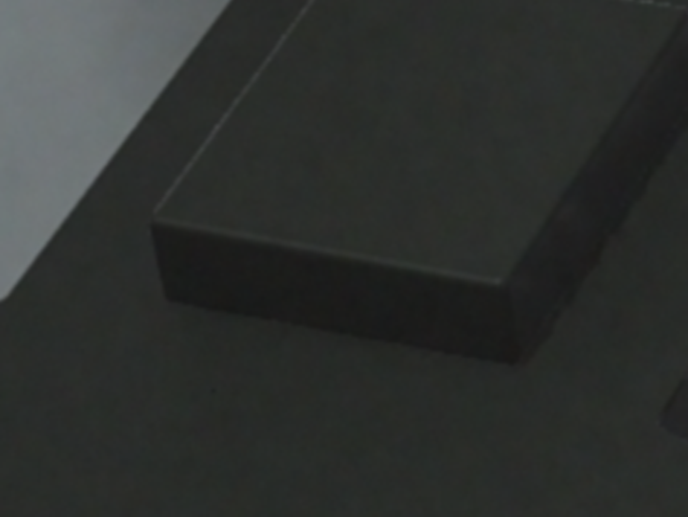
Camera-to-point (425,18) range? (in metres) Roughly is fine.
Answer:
It's about 3.8 m away.
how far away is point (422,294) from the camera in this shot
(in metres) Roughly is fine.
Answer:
Roughly 3.7 m.
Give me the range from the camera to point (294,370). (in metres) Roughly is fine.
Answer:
Approximately 3.7 m.
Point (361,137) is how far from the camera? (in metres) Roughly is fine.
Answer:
Depth: 3.7 m.
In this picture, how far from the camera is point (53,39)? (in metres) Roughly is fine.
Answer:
4.8 m, roughly.
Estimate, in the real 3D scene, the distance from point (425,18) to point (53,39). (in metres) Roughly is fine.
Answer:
Looks like 1.0 m.
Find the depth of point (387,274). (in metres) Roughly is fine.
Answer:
Point (387,274) sits about 3.7 m away.
